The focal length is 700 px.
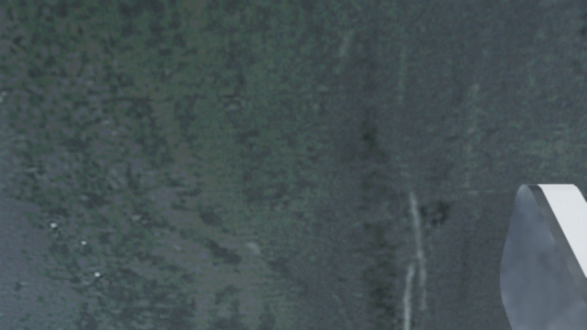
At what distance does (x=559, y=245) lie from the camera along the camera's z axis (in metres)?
0.09

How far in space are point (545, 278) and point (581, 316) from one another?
12 mm

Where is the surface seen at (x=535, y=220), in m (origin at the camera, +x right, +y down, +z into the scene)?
(0.032, 0.007, 0.093)

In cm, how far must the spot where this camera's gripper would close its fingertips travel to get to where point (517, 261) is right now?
4.4

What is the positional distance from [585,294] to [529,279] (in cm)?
1.7

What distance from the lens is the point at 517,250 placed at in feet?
0.33

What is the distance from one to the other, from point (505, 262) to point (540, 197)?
0.054 ft

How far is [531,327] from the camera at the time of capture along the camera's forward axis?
0.311ft

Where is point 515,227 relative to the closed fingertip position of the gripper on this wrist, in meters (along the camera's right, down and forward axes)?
(0.043, 0.002, -0.008)

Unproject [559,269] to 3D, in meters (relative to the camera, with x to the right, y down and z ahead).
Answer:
(0.032, 0.013, 0.085)

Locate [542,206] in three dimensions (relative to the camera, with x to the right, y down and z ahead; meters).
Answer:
(0.033, 0.006, 0.092)

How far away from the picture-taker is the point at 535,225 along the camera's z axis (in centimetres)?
9.3

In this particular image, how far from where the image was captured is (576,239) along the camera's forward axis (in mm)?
86

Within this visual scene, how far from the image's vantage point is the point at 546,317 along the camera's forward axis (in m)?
0.09

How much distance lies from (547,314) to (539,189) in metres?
0.02

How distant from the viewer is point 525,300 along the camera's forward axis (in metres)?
0.10

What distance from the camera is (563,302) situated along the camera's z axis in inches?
3.29

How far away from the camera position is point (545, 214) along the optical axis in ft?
0.30
